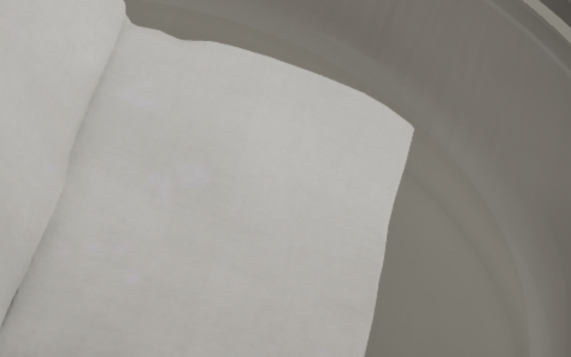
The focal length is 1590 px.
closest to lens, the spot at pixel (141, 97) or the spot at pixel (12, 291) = spot at pixel (12, 291)
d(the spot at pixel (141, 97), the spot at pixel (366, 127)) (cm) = 6.7
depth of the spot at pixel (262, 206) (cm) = 41.1
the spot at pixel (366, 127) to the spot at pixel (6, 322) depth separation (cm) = 9.8
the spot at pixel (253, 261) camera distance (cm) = 39.4
